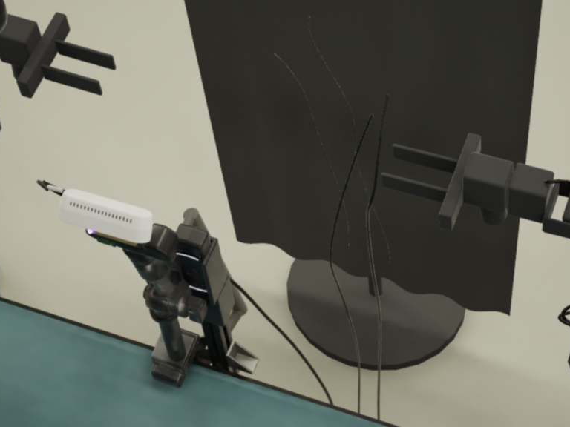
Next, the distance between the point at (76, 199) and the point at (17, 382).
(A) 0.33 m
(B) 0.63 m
A
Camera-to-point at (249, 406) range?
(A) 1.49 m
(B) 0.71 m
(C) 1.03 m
A
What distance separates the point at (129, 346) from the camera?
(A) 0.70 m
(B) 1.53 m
B
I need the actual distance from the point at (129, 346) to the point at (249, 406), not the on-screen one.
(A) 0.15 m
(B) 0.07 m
A
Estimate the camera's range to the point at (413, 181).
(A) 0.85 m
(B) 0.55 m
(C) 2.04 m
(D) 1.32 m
D
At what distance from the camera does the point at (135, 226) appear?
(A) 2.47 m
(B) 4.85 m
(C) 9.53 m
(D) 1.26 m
D
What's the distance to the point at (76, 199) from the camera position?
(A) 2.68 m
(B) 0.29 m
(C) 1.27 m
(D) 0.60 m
C
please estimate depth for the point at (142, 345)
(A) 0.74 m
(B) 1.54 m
B
